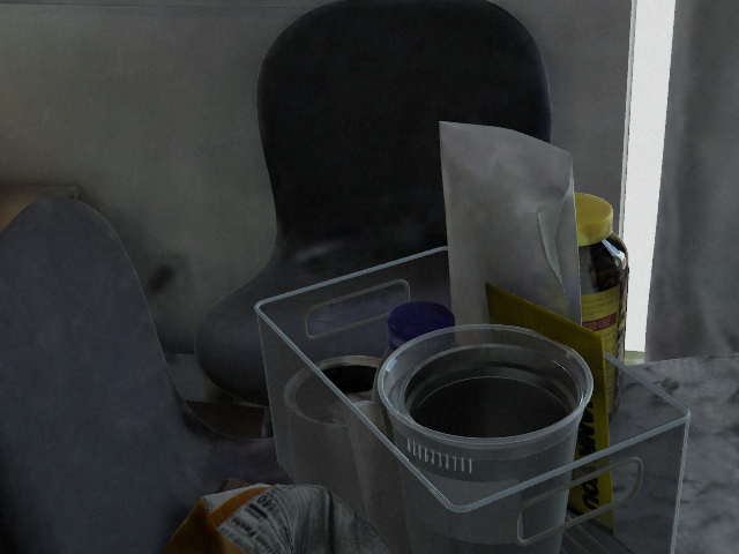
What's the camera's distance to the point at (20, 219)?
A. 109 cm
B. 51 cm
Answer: A
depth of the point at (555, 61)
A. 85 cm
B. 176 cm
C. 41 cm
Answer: B
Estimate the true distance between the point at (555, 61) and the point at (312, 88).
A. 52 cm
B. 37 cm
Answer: B
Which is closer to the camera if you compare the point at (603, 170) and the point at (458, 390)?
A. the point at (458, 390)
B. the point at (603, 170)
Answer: A
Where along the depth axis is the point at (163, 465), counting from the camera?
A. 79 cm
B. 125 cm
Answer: B
